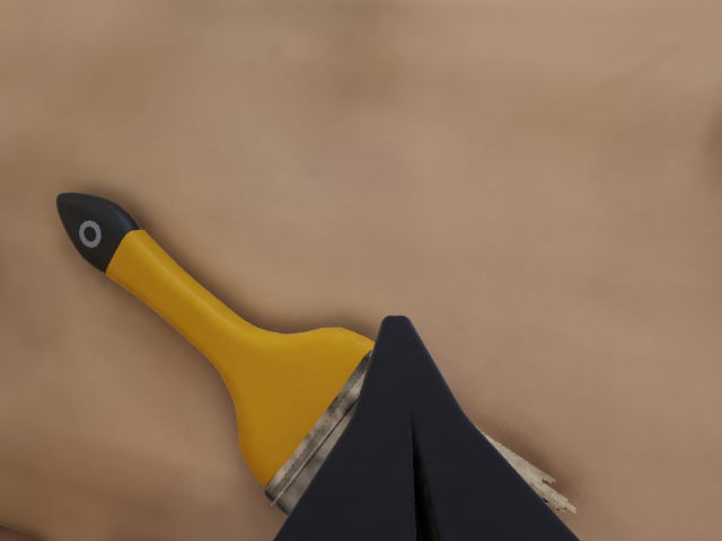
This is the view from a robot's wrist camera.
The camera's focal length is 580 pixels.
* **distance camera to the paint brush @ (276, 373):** 20.6 centimeters
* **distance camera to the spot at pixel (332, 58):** 19.6 centimeters
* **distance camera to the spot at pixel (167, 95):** 21.7 centimeters
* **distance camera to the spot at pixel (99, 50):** 22.2 centimeters
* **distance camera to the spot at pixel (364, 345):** 19.7 centimeters
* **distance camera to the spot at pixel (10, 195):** 24.7 centimeters
